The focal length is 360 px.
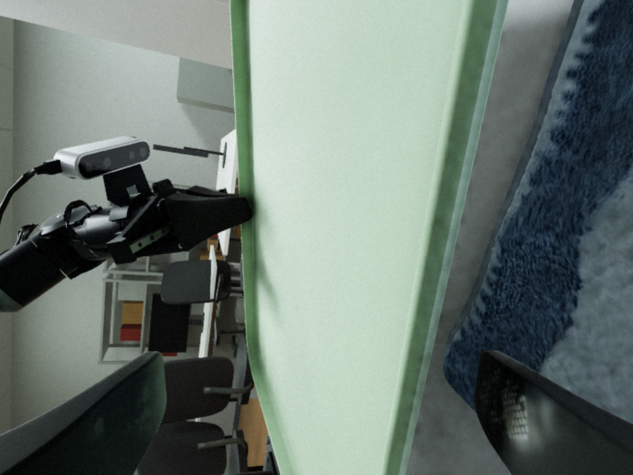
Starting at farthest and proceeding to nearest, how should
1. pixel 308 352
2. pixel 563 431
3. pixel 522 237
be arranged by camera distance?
pixel 308 352 → pixel 522 237 → pixel 563 431

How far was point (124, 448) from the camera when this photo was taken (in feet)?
0.302

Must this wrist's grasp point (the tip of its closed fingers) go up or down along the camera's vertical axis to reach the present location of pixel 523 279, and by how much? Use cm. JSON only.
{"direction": "up", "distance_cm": 2.4}

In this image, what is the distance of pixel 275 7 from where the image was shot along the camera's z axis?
20.8cm

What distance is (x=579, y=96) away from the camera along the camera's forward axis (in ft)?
0.542

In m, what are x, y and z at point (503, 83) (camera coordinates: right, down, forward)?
(0.115, -0.095, 0.225)

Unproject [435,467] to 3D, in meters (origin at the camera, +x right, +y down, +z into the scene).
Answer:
(0.082, 0.158, 0.250)

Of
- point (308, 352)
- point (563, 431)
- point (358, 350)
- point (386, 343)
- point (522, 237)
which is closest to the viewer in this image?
point (563, 431)

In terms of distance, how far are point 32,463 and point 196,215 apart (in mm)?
283

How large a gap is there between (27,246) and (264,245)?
0.871 feet

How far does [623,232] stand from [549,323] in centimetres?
5.2

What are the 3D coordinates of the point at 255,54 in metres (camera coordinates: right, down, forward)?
(-0.046, -0.136, 0.267)

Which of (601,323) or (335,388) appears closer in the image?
(601,323)

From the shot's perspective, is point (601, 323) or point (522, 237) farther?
point (522, 237)

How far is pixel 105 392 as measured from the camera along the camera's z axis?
86mm

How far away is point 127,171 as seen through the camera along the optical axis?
36.2 centimetres

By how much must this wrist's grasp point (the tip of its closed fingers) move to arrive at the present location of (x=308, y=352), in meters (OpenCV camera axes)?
(-0.006, 0.027, 0.110)

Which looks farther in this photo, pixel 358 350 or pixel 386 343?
pixel 358 350

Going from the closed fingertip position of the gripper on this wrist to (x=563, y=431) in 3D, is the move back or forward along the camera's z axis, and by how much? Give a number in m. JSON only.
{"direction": "back", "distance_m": 0.034}

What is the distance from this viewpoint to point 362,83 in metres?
0.126

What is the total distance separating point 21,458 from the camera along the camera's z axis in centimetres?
6.1

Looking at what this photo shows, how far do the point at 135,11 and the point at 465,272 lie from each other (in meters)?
1.108

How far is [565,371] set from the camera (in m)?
0.147

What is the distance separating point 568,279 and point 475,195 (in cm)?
9.3

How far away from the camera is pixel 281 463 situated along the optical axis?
29.9 centimetres

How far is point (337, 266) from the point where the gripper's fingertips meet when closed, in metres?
0.061

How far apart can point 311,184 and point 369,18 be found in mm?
84
